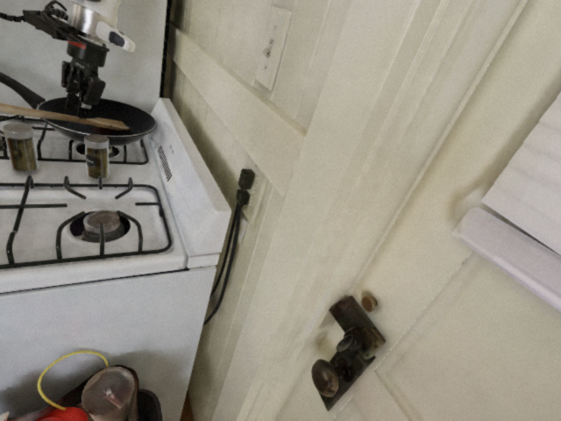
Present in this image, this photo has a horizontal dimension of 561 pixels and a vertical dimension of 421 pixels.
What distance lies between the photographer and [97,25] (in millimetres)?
611

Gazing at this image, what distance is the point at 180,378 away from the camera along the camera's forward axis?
0.765 metres

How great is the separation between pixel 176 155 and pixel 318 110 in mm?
432

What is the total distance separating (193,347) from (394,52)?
0.715 meters

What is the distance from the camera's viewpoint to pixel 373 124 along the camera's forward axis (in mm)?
311

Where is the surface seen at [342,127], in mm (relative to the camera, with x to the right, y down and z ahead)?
(69, -93, 334)

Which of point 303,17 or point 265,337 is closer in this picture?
point 303,17

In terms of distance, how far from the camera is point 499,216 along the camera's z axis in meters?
0.326

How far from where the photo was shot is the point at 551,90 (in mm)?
285

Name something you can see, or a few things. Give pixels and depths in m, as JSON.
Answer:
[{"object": "wooden utensil", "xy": [111, 124], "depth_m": 0.798}, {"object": "shaker", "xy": [27, 151], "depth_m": 0.573}, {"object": "translucent container", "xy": [99, 401], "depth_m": 0.511}]

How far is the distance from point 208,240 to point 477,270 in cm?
40.4

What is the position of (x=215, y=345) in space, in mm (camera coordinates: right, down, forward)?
(-187, 383, 838)

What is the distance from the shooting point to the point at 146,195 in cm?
68.3

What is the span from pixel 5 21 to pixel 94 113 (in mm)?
274

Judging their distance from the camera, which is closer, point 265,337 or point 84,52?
point 265,337

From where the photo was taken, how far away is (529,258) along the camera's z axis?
27.2 centimetres

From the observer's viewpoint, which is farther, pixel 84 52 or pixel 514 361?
pixel 84 52

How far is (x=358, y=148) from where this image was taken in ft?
1.059
